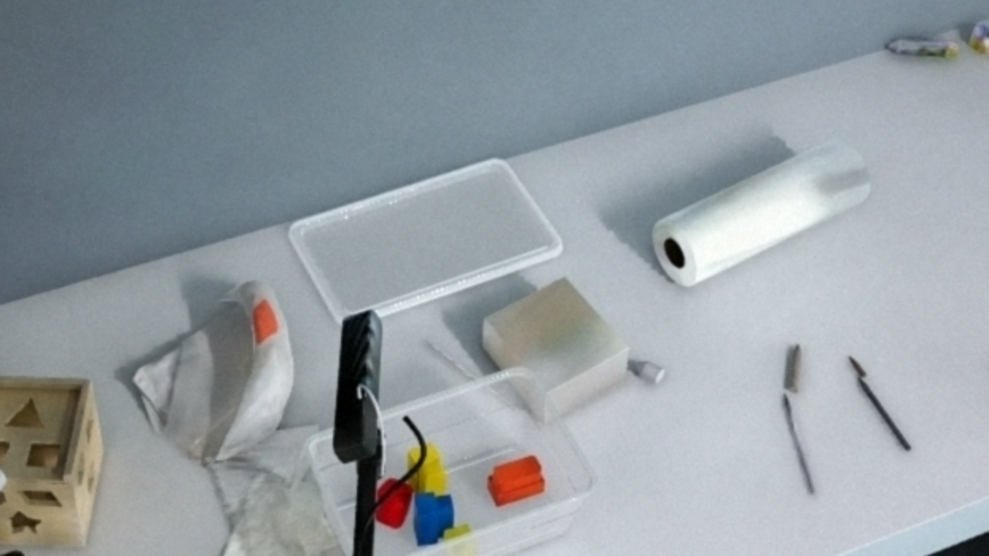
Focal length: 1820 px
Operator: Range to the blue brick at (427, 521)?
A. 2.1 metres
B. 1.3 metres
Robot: A
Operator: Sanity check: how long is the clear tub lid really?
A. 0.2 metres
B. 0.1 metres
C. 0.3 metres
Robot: C
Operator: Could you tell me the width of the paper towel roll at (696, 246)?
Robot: 0.1 metres
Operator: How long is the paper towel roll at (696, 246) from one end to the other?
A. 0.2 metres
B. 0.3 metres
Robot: B
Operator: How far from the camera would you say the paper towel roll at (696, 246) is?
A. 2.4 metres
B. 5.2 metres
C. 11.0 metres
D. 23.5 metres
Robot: A
